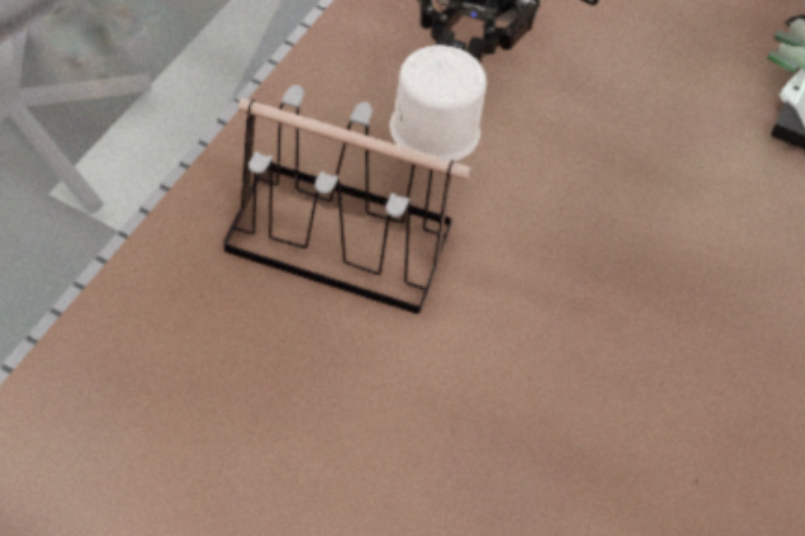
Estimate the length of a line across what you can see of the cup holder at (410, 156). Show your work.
Physical size ≈ 20.6 cm
Opposite edges: (308, 279), (366, 102)
Apparent size = √((366 - 308)² + (279 - 102)²) = 186 px
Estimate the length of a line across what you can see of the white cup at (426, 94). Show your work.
Physical size ≈ 8.7 cm
Opposite edges: (397, 88), (482, 106)
Apparent size = √((482 - 397)² + (106 - 88)²) = 87 px
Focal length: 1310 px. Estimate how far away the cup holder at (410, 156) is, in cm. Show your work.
Distance = focal length × physical size / apparent size = 1310 × 20.6 / 186 = 145.1 cm
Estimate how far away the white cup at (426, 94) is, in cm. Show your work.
Distance = focal length × physical size / apparent size = 1310 × 8.7 / 87 = 131.0 cm
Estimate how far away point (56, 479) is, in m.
1.257
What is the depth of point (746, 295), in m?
1.433
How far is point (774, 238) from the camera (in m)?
1.489
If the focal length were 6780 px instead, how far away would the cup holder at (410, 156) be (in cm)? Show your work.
Distance = focal length × physical size / apparent size = 6780 × 20.6 / 186 = 750.9 cm
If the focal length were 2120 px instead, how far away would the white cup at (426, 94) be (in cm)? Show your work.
Distance = focal length × physical size / apparent size = 2120 × 8.7 / 87 = 212.0 cm
